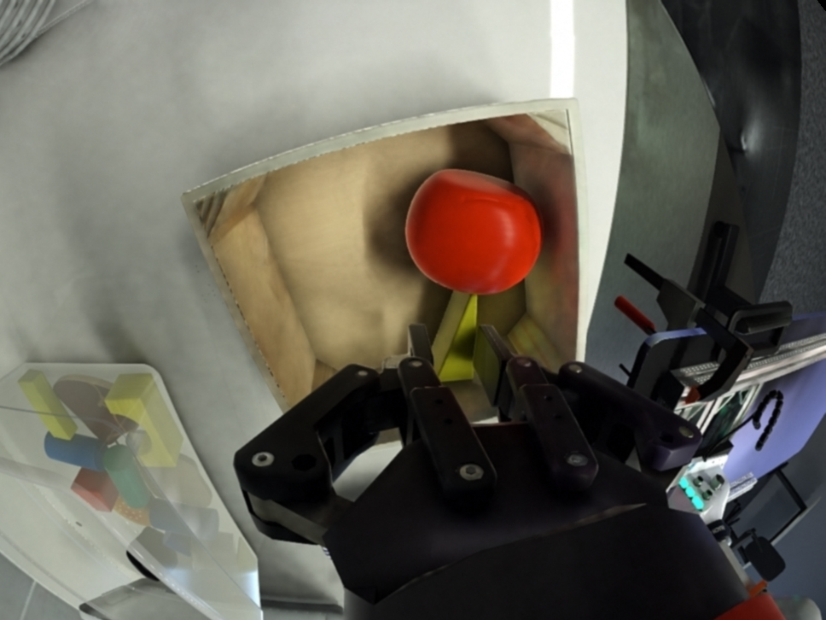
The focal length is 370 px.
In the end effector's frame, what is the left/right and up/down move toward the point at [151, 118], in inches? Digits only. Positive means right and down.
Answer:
(-5.7, -4.5)
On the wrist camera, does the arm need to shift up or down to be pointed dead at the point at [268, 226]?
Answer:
up
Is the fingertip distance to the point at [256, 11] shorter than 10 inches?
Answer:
Yes.
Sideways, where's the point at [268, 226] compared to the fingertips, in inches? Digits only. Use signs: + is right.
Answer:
-3.3
